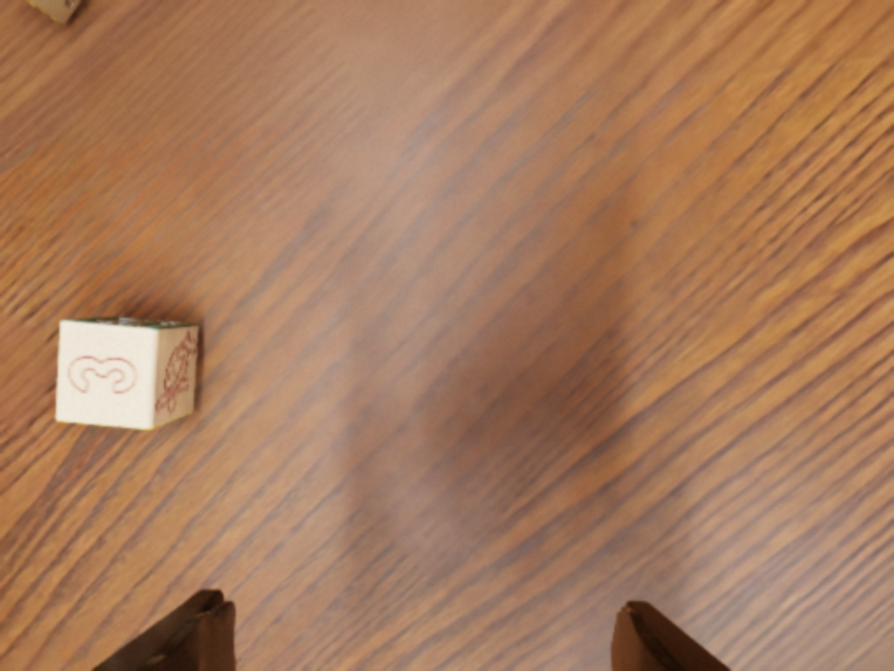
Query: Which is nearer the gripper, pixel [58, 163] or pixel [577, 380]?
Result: Pixel [577, 380]
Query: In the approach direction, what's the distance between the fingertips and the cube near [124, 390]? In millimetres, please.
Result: ~88 mm
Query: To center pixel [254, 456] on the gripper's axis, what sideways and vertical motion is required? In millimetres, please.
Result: 64 mm left, 33 mm down
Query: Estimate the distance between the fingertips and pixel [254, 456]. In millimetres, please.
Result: ~131 mm
